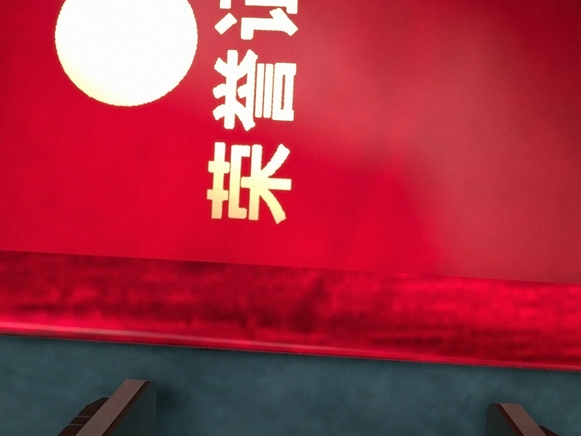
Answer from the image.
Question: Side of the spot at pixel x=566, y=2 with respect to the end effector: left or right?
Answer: Right.

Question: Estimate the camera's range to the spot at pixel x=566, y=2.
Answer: 13.9 centimetres.

